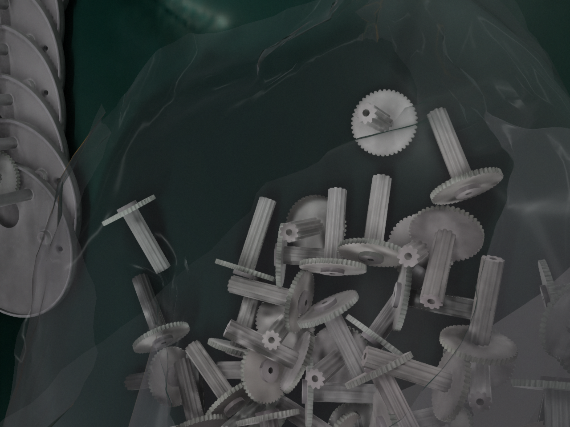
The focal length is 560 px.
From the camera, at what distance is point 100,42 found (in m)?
0.218

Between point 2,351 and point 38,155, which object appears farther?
point 2,351

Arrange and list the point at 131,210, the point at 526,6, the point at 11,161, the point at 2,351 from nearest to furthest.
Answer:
1. the point at 526,6
2. the point at 131,210
3. the point at 11,161
4. the point at 2,351

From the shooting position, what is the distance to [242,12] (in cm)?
19.6

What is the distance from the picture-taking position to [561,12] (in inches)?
6.31

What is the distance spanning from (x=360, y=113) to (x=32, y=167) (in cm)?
13.7

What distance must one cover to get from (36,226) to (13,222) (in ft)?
0.050

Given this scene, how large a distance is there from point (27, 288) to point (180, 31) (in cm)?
12.1

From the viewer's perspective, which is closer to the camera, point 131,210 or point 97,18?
point 131,210

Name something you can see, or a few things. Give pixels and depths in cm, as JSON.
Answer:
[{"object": "gear", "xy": [147, 237], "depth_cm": 20.4}]

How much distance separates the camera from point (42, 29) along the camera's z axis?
21.6cm

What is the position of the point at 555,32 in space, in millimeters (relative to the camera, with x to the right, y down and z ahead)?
(77, -52, 161)

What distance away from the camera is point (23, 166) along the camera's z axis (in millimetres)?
219

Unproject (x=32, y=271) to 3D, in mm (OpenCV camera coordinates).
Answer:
(-103, 24, 228)

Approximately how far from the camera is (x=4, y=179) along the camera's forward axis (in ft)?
0.719

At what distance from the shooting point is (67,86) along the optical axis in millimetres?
224

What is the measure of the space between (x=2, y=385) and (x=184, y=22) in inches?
6.83

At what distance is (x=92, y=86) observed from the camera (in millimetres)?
220
